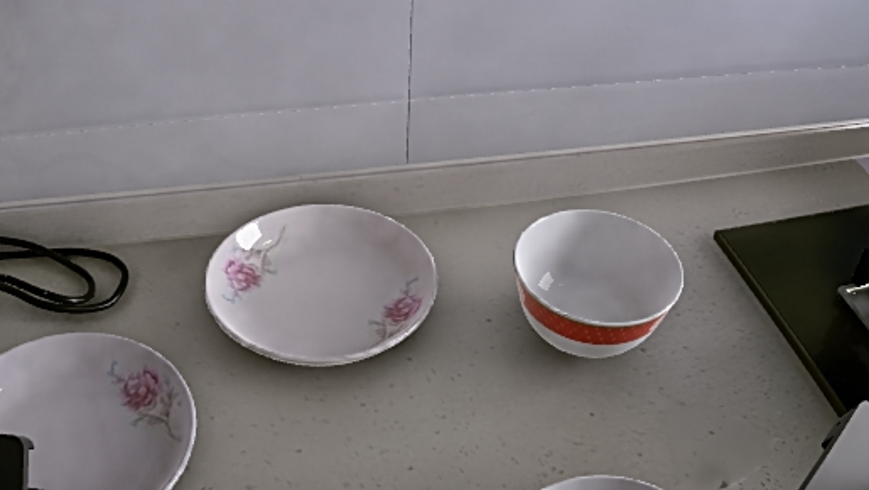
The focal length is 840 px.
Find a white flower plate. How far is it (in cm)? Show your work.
Location: (321, 316)
Endpoints: (204, 285), (437, 285)
Size in the image = 437 − 204 = 233 px
Physical size ≈ 15.1 cm
Distance from the camera = focal length × physical size / size in the image = 840 × 15.1 / 233 = 54.4 cm
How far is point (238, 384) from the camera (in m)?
0.497
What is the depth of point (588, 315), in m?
0.522
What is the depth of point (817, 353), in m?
0.474
